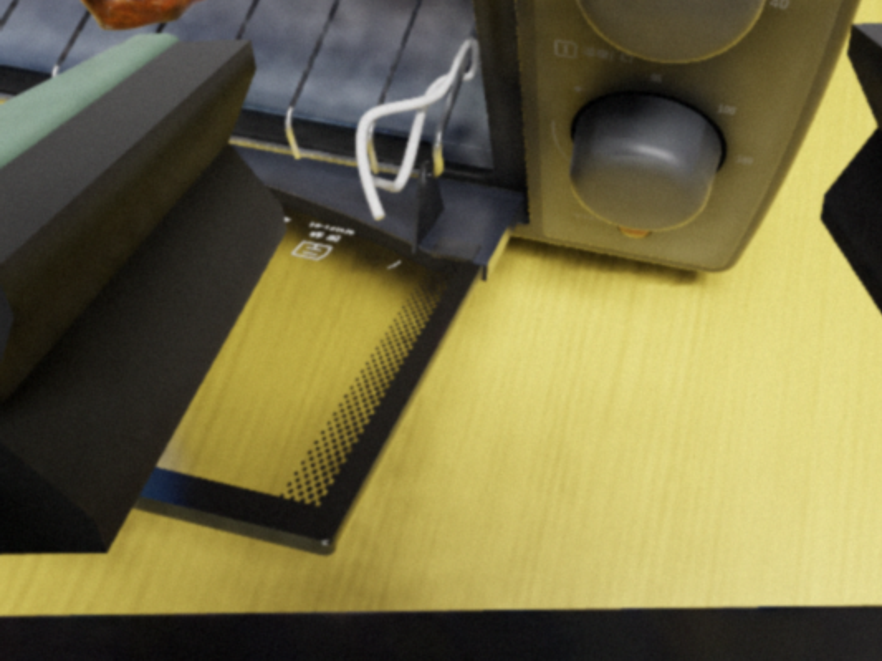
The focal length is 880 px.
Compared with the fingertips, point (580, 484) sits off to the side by 1.2 cm right.
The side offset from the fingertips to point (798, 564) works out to 7.5 cm right.
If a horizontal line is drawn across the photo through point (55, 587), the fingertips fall above it.
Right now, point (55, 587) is 23.6 cm from the gripper tips.
